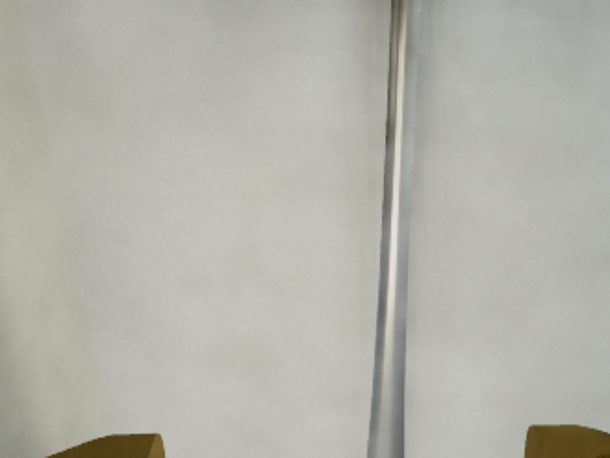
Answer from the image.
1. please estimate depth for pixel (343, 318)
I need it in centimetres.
15.9 cm
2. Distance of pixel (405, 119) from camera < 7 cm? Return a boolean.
false
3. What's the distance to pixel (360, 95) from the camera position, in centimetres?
14.4 cm
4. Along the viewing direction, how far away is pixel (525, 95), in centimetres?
14.3 cm
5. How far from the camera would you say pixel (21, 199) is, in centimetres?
15.4 cm
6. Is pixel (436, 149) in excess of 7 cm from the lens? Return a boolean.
true
